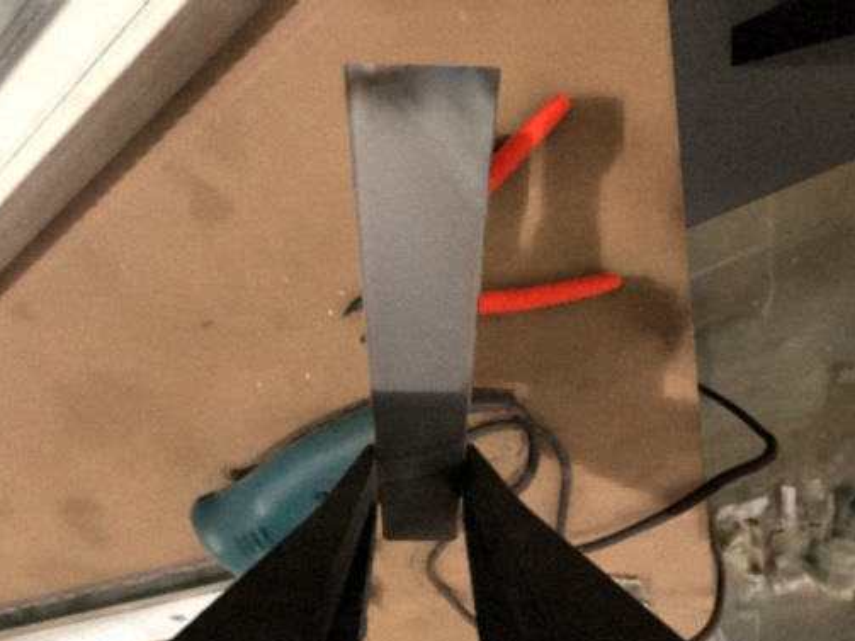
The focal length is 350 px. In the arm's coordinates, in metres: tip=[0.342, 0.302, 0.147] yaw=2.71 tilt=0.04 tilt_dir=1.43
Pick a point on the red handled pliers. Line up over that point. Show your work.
Red handled pliers: pixel (602, 283)
Going straight down, the gripper lands at: (416, 312)
Error right in the image ≈ 0.099 m
Error up in the image ≈ 0.021 m
Image right, in the arm's axes = (cos(yaw), sin(yaw)) = (cos(2.71), sin(2.71)) = (-0.908, 0.418)
Image up, in the arm's axes = (-sin(yaw), cos(yaw)) = (-0.418, -0.908)
Move = error right * image right + error up * image up = 0.099 * (-0.908, 0.418) + 0.021 * (-0.418, -0.908) = (-0.099, 0.022) m
Goal = tip + move = (0.342, 0.302) + (-0.099, 0.022) = (0.243, 0.324) m
Length of the move = sqrt((-0.099)^2 + 0.022^2) = 0.101 m
Lined up before moving (within 0.02 m)? 0.101 >= 0.02, so no
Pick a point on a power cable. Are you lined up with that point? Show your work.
Power cable: pixel (675, 510)
Going straight down, the gripper lands at: (416, 312)
Error right in the image ≈ 0.204 m
Error up in the image ≈ -0.165 m
Image right, in the arm's axes = (cos(yaw), sin(yaw)) = (cos(2.71), sin(2.71)) = (-0.908, 0.418)
Image up, in the arm's axes = (-sin(yaw), cos(yaw)) = (-0.418, -0.908)
Move = error right * image right + error up * image up = 0.204 * (-0.908, 0.418) + (-0.165) * (-0.418, -0.908) = (-0.116, 0.235) m
Goal = tip + move = (0.342, 0.302) + (-0.116, 0.235) = (0.226, 0.537) m
Length of the move = sqrt((-0.116)^2 + 0.235^2) = 0.262 m
Lined up (within 0.02 m)? 0.262 >= 0.02, so no
